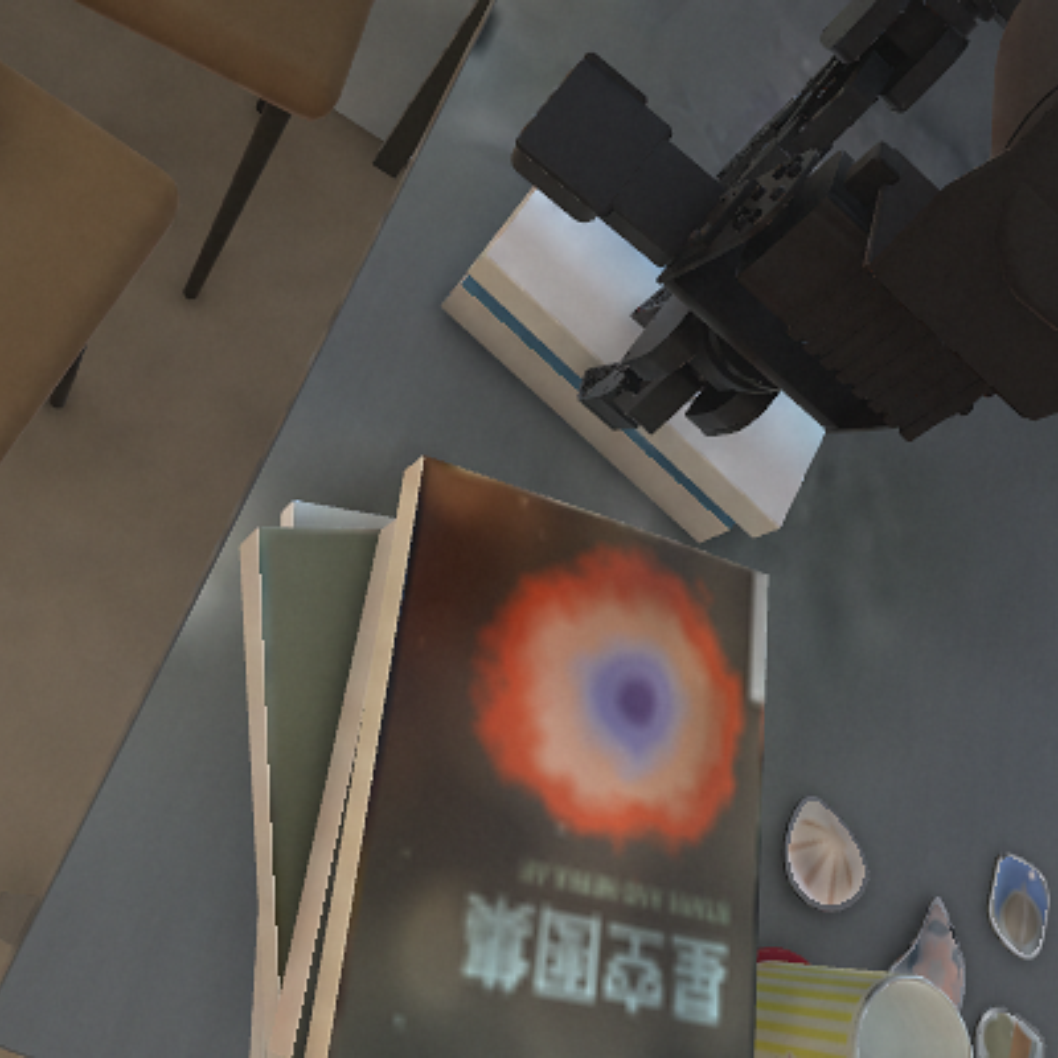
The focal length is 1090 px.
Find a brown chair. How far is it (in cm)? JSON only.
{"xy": [302, 43], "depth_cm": 100.2}
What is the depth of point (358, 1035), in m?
0.352
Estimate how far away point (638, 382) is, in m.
0.540
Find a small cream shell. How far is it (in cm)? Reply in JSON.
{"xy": [826, 874], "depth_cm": 64.3}
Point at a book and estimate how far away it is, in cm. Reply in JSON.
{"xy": [326, 839], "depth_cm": 39.9}
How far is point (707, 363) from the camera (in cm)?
44.5
